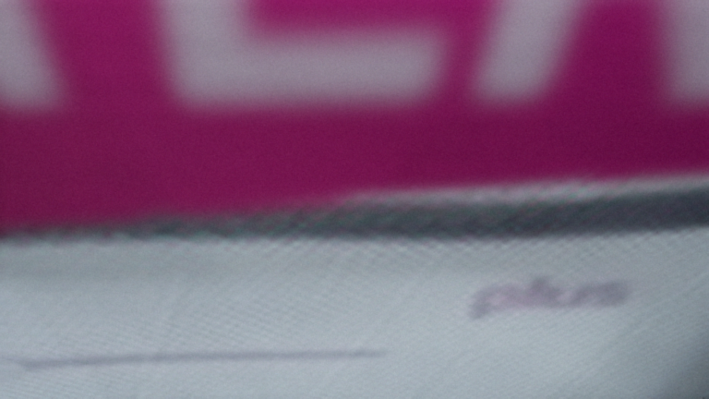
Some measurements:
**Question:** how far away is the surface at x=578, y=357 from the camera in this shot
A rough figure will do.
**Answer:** Maybe 0.07 m.

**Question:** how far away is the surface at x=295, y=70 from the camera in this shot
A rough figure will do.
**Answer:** Maybe 0.04 m.

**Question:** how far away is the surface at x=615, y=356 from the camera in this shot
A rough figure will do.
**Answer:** Maybe 0.07 m.

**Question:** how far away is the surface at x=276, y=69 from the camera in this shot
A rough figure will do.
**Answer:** Maybe 0.04 m.

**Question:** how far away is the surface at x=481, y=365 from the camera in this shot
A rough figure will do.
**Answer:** Maybe 0.07 m.

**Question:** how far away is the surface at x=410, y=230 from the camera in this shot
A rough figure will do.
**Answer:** Maybe 0.05 m.

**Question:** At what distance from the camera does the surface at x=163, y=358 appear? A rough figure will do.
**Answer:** I'd say 0.06 m.

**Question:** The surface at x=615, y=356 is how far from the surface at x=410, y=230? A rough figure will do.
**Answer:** Looks like 0.03 m.

